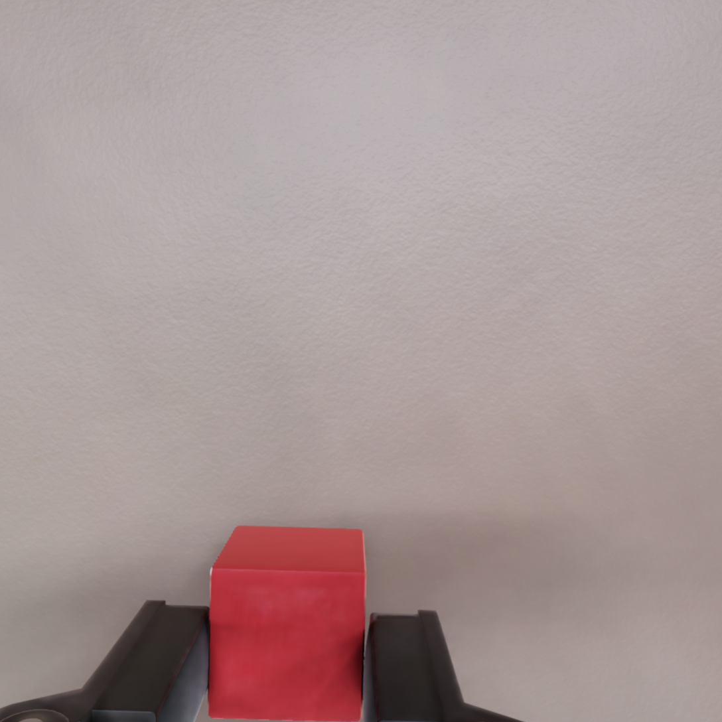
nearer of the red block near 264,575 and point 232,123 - The red block near 264,575
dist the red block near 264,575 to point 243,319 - 0.088 meters
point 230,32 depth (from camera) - 0.212 meters
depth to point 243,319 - 0.216 meters
